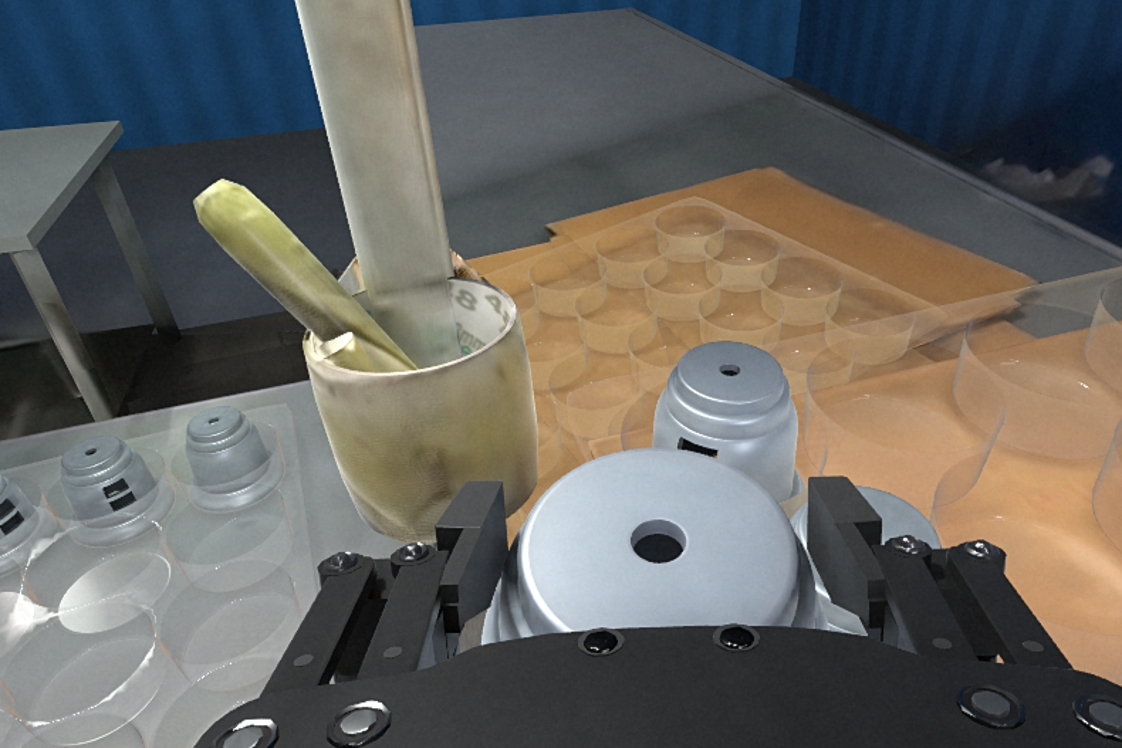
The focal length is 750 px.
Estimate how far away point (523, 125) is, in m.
1.69
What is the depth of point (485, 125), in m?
1.69
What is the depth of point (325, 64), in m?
0.29
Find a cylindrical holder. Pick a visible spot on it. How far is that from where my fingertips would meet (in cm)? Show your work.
Where the fingertips would meet: pixel (657, 522), depth ≈ 14.0 cm
Cylindrical holder: pixel (379, 437), depth ≈ 30.3 cm
Ahead = object depth - fingertip depth = 30.3 - 14.0 = 16.3 cm
Right of the fingertips ≈ -10.7 cm
Down from the fingertips ≈ 0.2 cm
Distance = sqrt(ahead^2 + right^2 + down^2) = sqrt(16.3^2 + (-10.7)^2 + 0.2^2) = 19.5 cm
